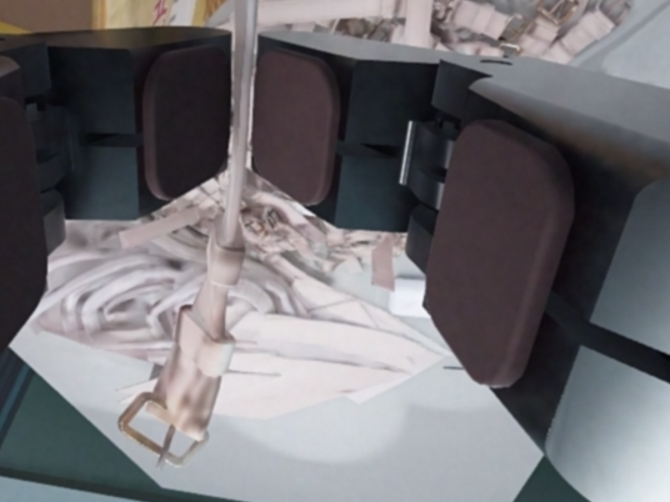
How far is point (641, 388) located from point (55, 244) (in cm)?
8.7

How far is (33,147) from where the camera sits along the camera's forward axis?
65 millimetres

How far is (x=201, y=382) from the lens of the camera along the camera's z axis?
15.7 cm

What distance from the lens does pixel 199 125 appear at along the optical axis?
0.365 feet

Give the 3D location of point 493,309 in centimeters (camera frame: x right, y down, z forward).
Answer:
(1.7, 0.6, 6.6)

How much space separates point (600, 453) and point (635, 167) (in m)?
0.028

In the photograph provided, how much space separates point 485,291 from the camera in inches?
2.66

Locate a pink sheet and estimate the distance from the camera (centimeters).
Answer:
(284,392), 111.4 centimeters

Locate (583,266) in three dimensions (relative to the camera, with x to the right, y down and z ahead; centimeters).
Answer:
(2.3, 0.1, 5.6)

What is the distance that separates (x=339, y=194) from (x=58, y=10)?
358 millimetres

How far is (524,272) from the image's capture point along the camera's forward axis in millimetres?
60

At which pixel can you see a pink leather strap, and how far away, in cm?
(203, 366), 15.1 cm

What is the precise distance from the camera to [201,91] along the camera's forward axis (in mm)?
109

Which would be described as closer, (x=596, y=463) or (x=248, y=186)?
(x=596, y=463)

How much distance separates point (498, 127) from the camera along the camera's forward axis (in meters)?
0.065

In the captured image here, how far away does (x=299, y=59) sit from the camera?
105 mm

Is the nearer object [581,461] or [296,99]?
[581,461]

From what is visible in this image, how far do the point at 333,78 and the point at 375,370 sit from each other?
0.936 meters
